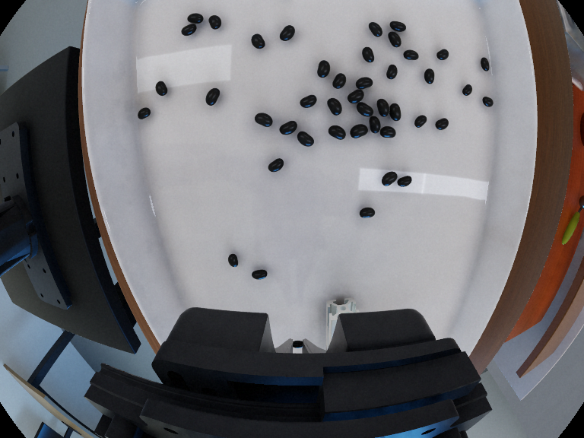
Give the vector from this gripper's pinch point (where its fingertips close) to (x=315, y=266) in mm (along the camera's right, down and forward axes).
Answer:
(11, -53, 4)

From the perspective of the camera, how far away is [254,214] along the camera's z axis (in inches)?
5.28

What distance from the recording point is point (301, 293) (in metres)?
0.155

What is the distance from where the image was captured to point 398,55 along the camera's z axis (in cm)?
10.2

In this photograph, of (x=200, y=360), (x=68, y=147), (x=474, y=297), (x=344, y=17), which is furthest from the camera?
(x=474, y=297)

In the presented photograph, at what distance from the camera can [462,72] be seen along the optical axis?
10.3 cm

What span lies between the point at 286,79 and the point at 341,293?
138mm

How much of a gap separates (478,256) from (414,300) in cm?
6.5

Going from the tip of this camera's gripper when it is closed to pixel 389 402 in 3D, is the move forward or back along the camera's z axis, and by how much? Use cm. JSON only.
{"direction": "back", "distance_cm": 11.7}

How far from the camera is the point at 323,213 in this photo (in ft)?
0.443

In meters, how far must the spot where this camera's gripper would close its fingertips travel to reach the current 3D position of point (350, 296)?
0.049

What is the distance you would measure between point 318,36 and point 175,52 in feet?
0.261

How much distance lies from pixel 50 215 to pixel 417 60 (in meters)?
0.315

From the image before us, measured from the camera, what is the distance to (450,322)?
6.99 inches

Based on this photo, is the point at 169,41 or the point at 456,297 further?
the point at 456,297

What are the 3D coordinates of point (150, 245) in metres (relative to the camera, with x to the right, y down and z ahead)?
(-0.088, 0.016, 0.130)

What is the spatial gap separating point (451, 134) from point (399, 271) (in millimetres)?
98

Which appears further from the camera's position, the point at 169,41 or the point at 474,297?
the point at 474,297

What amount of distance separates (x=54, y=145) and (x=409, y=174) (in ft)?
0.885

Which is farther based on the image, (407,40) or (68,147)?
(68,147)

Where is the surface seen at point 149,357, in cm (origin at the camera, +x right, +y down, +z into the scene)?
(-101.1, 97.9, 127.3)

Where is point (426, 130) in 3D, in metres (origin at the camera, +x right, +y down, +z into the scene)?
(0.079, -0.052, 0.118)

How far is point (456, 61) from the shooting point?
0.330 ft

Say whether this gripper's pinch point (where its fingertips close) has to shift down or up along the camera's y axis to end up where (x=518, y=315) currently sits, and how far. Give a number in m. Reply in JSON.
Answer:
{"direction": "down", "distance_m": 0.047}

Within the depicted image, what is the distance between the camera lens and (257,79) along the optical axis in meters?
0.108

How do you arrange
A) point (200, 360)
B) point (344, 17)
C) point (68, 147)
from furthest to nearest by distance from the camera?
1. point (68, 147)
2. point (344, 17)
3. point (200, 360)

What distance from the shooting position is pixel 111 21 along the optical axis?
0.072 m
